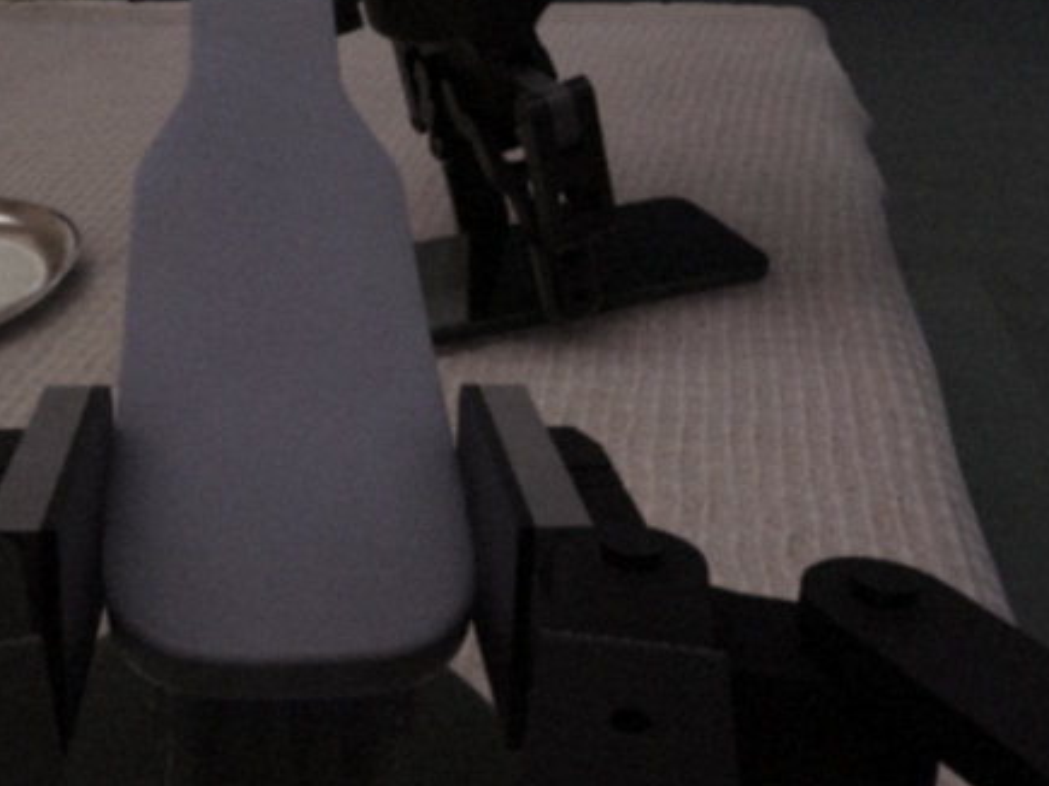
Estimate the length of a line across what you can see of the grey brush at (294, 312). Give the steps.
True size ≈ 3.8 cm
Endpoints: (123, 312), (426, 312)
Apparent size = 426 - 123 = 303 px
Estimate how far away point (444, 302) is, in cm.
53.7
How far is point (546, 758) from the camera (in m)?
0.079
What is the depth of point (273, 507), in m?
0.147
